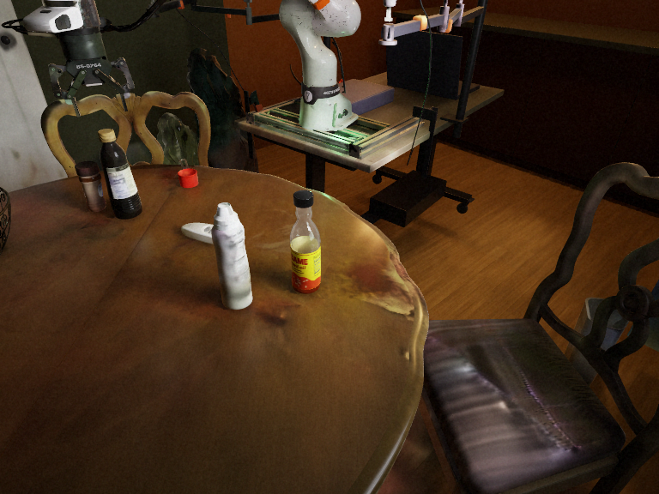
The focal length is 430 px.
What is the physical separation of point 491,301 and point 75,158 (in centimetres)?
240.1

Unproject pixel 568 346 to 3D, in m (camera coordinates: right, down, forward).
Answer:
(0.875, 0.366, 1.580)

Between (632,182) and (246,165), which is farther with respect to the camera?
(246,165)

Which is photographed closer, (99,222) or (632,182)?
(632,182)

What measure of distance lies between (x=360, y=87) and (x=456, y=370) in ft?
4.058

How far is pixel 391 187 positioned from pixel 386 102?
0.504 metres

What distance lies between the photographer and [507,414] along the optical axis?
3.037 ft

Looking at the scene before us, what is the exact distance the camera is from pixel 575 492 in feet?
4.184

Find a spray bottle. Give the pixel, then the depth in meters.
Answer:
(232,231), 0.707 meters

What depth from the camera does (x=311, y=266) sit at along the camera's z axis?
0.793 metres

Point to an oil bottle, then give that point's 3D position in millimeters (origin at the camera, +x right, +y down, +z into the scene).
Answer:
(306,247), at (-40, 1, 767)

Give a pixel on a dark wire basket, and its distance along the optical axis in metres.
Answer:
[9, 204], 0.877 metres

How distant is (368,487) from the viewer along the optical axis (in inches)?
21.32

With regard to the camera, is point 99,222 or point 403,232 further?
point 403,232

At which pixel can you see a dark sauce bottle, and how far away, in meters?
[127, 205], 1.025 meters

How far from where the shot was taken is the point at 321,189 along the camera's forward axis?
1.660 m

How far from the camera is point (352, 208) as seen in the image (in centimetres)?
263.1

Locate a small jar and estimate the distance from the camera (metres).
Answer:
[91,189], 1.037 metres

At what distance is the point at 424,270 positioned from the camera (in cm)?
214.0

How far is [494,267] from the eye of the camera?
2.172 m

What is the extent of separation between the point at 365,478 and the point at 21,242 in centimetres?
89.7

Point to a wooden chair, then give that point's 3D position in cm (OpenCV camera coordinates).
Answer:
(497, 379), at (38.8, 30.7, 99.8)

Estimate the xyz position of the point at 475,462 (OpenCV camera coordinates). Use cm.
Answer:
(28.9, 42.6, 85.3)
